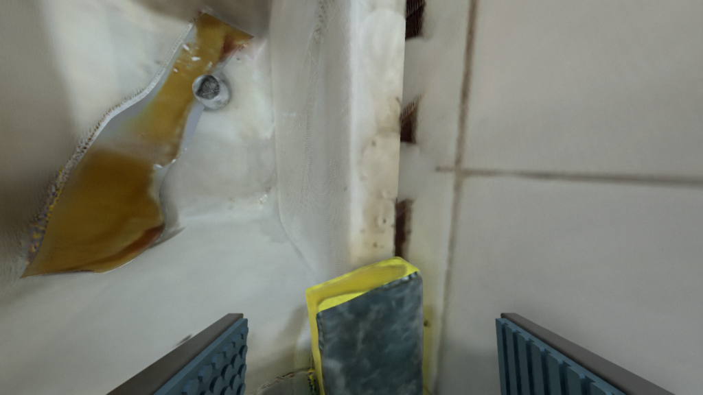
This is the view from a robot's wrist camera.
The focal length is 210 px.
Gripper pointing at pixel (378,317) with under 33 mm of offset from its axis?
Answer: yes
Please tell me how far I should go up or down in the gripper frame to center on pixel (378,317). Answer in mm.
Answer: 11 down
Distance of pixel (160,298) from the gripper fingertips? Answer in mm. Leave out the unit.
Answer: 194
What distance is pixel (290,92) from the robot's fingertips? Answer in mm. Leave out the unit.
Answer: 230
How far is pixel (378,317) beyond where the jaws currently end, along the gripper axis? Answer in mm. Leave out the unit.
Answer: 40
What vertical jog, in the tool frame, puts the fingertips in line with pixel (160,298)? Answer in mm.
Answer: 23 down
